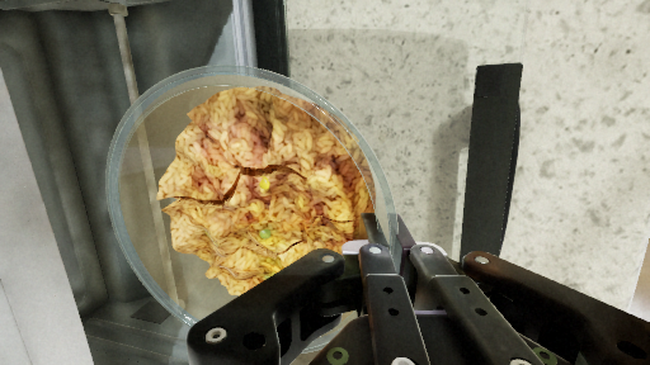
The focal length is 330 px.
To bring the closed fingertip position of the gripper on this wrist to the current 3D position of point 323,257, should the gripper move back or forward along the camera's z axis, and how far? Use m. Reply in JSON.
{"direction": "back", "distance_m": 0.052}

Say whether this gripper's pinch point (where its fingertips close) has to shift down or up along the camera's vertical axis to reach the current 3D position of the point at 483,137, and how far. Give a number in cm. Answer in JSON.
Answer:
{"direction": "up", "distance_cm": 5.2}

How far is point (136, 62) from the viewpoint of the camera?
27.2cm

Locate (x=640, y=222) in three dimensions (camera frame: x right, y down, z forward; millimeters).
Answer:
(228, 29, 238)

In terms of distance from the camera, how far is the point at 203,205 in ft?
0.646

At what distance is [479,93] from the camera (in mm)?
191

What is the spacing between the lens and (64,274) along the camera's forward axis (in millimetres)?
146

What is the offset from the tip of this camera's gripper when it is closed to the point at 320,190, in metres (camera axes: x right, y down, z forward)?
(-0.030, -0.021, 0.006)

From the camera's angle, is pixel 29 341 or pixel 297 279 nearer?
pixel 297 279

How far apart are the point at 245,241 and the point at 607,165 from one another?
0.256 meters

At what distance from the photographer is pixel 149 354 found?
27.2 cm

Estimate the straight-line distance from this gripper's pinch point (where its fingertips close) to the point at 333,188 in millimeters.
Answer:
32

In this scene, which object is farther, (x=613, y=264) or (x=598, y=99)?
(x=613, y=264)

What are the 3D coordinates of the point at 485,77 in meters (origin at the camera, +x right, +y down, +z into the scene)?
(0.091, -0.060, 0.187)

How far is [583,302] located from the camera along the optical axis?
99 mm

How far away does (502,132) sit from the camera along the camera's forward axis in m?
0.192

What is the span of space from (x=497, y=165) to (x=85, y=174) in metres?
0.341

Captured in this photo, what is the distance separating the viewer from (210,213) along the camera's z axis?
19.2cm

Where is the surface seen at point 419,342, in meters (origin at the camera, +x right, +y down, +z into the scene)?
(0.022, 0.037, 0.076)

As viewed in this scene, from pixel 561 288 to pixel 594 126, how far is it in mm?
183

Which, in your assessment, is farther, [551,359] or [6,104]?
[6,104]

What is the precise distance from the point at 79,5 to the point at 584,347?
35.0 centimetres

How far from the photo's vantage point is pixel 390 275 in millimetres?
102

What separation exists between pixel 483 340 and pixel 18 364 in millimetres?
178

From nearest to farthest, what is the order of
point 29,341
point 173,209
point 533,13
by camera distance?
1. point 29,341
2. point 173,209
3. point 533,13

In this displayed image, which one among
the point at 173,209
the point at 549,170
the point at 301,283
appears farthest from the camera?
the point at 549,170

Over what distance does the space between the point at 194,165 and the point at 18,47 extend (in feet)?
0.675
